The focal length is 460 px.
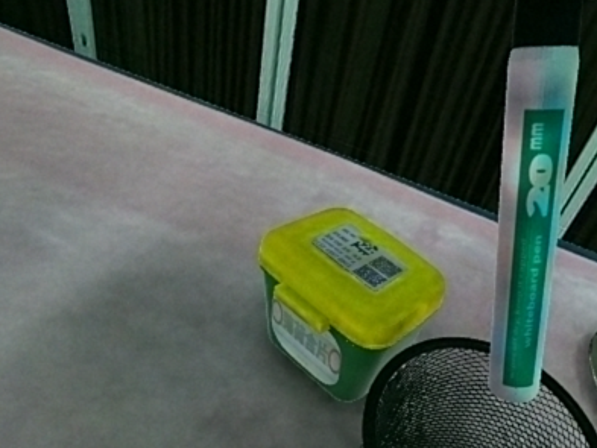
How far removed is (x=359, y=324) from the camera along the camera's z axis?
0.654 feet

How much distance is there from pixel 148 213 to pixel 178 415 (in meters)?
0.171

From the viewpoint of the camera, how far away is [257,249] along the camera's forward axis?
351 mm

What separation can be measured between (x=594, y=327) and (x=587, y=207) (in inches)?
17.32

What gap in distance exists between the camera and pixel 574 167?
69.8 centimetres

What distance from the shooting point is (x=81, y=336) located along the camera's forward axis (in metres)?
0.276

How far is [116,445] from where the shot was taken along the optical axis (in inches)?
8.91

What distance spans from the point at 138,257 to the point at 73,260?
0.035 m

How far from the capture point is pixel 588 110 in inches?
25.76

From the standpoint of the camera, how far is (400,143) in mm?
766

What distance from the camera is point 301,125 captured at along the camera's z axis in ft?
2.621

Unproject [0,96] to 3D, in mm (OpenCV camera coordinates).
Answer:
(-238, -102, 474)

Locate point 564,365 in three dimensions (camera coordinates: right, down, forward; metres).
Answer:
(0.192, 0.102, 0.286)

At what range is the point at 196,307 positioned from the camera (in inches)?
11.81

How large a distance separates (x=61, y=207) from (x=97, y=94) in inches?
6.73

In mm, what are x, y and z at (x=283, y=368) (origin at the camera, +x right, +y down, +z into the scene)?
(-6, 85, 267)
